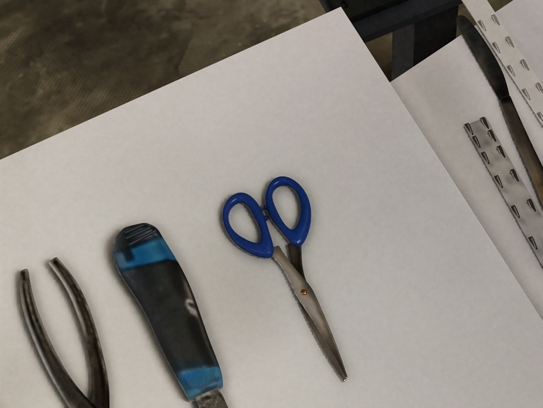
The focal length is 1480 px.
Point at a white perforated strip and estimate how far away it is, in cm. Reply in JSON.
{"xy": [521, 79], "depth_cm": 118.6}
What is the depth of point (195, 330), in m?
1.065
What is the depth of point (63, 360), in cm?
108.0
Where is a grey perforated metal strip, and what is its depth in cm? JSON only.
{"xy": [517, 188], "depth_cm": 114.0}
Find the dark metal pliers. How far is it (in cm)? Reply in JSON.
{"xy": [102, 392], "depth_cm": 105.7}
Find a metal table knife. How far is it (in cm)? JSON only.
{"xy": [496, 81], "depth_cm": 118.7}
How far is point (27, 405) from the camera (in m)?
1.065
